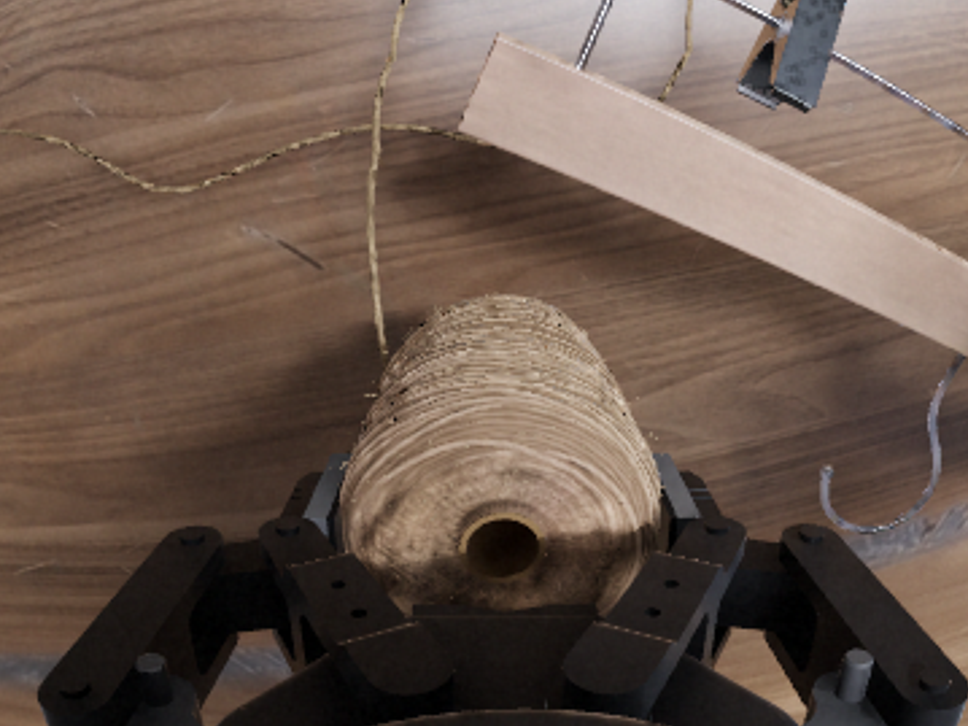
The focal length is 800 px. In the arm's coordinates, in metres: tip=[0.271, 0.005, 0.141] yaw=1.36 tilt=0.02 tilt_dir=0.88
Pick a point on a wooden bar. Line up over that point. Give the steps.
Wooden bar: pixel (848, 244)
Going straight down, the gripper lands at: (490, 339)
Error right in the picture ≈ 0.099 m
Error up in the picture ≈ 0.057 m
Picture right, in the arm's axes = (cos(yaw), sin(yaw)) = (cos(1.36), sin(1.36)) = (0.209, 0.978)
Picture up, in the arm's axes = (-sin(yaw), cos(yaw)) = (-0.978, 0.209)
Move = error right × picture right + error up × picture up = 0.099 × (0.209, 0.978) + 0.057 × (-0.978, 0.209) = (-0.035, 0.109) m
Target = tip + move = (0.271, 0.005) + (-0.035, 0.109) = (0.236, 0.114) m
Distance to move = √((-0.035)² + 0.109²) = 0.114 m
Lined up before the move (within 0.02 m)? 0.114 ≥ 0.02, so no
